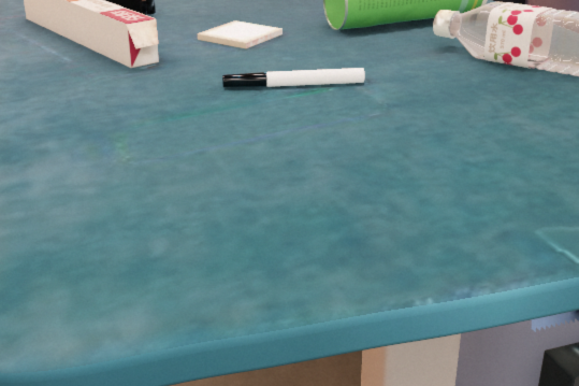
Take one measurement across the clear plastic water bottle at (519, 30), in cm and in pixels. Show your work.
True size ~ 6.8 cm
Opposite edges: (514, 65), (523, 4)
Apparent size = sqrt((523 - 514)**2 + (65 - 4)**2) = 62 px
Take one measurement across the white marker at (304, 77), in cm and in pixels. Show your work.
True size ~ 10.3 cm
Opposite edges: (266, 79), (365, 75)
Apparent size = sqrt((365 - 266)**2 + (79 - 75)**2) = 99 px
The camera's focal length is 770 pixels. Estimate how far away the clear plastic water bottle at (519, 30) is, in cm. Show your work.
Depth = focal length * true size / apparent size = 770 * 6.8 / 62 = 84.5 cm
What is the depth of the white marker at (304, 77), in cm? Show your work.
Depth = focal length * true size / apparent size = 770 * 10.3 / 99 = 80.1 cm
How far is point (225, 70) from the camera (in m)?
0.862
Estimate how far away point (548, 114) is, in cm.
71.1
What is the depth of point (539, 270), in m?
0.477
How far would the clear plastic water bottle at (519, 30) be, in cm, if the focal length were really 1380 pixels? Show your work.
Depth = focal length * true size / apparent size = 1380 * 6.8 / 62 = 151.4 cm
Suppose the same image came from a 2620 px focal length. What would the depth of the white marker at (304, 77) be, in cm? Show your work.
Depth = focal length * true size / apparent size = 2620 * 10.3 / 99 = 272.6 cm
